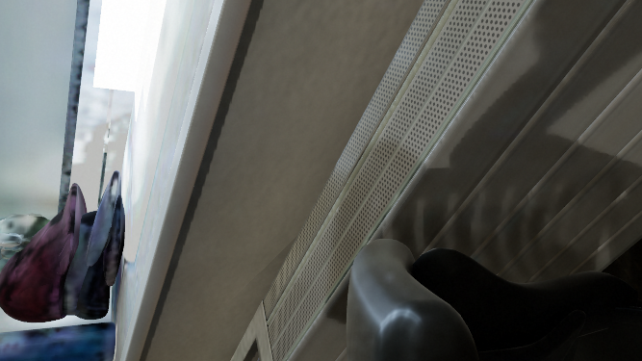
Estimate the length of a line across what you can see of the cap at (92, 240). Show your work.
True size ≈ 22.4 cm
Edge pixels: (73, 315), (107, 184)
Apparent size = √((107 - 73)² + (315 - 184)²) = 135 px
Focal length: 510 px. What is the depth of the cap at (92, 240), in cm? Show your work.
Distance from the camera = focal length × true size / apparent size = 510 × 22.4 / 135 = 84.6 cm
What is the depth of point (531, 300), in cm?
32.4
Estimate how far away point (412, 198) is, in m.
0.452
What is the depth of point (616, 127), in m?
0.474
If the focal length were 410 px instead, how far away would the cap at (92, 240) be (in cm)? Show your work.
Distance from the camera = focal length × true size / apparent size = 410 × 22.4 / 135 = 68.0 cm
